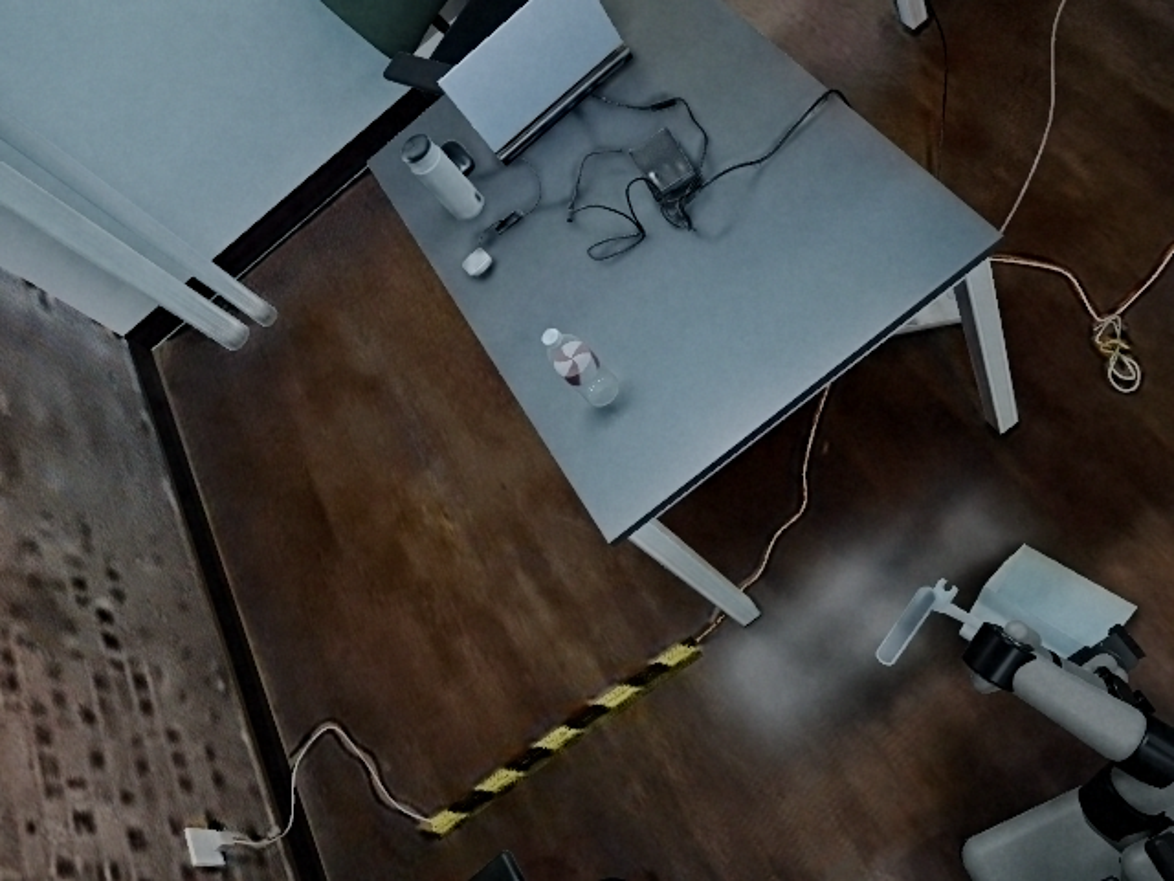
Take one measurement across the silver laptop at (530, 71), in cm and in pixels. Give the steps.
Physical size ≈ 35.3 cm
Endpoints: (471, 123), (603, 9)
Apparent size = √((603 − 471)² + (123 − 9)²) = 174 px
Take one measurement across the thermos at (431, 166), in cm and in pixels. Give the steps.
Physical size ≈ 22.0 cm
Endpoints: (407, 139), (476, 216)
Apparent size = √((476 − 407)² + (216 − 139)²) = 103 px
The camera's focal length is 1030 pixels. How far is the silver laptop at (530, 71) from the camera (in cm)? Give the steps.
Distance from the camera = focal length × physical size ÷ apparent size = 1030 × 35.3 ÷ 174 = 209.0 cm
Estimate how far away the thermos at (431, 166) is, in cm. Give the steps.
Distance from the camera = focal length × physical size ÷ apparent size = 1030 × 22.0 ÷ 103 = 220.0 cm
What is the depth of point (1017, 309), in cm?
242.2
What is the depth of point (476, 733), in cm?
260.9
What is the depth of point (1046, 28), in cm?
268.4
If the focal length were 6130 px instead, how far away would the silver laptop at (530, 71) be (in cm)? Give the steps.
Distance from the camera = focal length × physical size ÷ apparent size = 6130 × 35.3 ÷ 174 = 1243.6 cm
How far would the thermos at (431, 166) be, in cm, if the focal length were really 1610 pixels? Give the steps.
Distance from the camera = focal length × physical size ÷ apparent size = 1610 × 22.0 ÷ 103 = 343.9 cm
